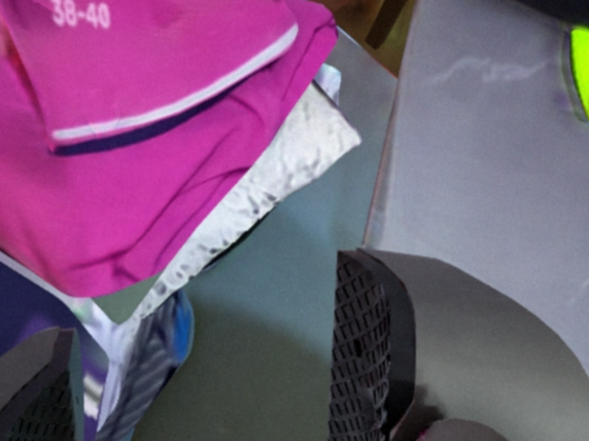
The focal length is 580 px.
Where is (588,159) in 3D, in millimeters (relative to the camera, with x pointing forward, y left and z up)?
(408, -197, 42)

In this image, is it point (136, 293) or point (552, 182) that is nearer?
point (136, 293)

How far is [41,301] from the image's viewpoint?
0.858 ft

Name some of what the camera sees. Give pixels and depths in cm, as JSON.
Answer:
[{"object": "folded pink shirt", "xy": [182, 45], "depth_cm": 24.8}]

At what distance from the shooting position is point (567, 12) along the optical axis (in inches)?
16.32

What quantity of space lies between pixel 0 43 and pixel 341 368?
9.17 inches

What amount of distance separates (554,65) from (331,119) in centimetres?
18.6

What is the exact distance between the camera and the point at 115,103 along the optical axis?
0.786 feet

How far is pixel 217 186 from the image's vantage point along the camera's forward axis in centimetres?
25.2

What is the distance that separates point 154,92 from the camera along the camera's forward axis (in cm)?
24.2

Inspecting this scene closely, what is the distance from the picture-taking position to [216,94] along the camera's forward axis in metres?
0.24

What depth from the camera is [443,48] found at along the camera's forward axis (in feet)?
1.35

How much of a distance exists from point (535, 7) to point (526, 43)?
2.5 cm

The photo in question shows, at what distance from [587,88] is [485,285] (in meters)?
0.39

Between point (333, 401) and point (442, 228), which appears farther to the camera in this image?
point (442, 228)

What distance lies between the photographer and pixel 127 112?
23.8 cm

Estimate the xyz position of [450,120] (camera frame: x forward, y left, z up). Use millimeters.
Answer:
(400, -104, 68)

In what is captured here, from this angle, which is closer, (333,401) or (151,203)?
(333,401)
